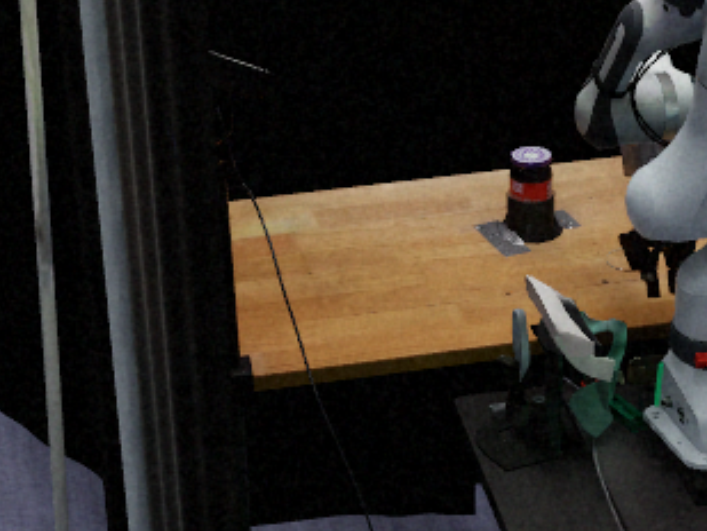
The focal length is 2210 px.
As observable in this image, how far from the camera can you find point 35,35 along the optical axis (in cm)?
391.6

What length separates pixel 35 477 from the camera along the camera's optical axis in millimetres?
4618

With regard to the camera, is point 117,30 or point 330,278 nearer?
point 117,30

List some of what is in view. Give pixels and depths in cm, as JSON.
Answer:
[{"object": "dark jar", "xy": [527, 191], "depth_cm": 359.3}]

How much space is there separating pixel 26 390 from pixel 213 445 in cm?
179.5

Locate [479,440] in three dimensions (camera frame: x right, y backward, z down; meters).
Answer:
(0.178, -3.110, 0.247)

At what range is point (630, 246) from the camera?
3198 mm

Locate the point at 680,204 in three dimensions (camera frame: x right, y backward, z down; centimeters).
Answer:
(42.4, -285.2, -7.9)

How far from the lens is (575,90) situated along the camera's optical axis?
4.129 meters

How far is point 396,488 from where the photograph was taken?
4413mm

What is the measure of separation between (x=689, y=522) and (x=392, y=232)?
0.945 m

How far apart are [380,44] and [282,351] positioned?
0.848m

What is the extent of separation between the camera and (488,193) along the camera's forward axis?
149.19 inches

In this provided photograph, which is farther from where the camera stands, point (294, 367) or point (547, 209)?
point (547, 209)

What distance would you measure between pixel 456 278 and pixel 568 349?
56.2 cm

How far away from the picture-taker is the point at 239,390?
3.261 meters

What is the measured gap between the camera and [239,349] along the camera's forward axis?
325.9cm

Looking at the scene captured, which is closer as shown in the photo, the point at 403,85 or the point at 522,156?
the point at 522,156
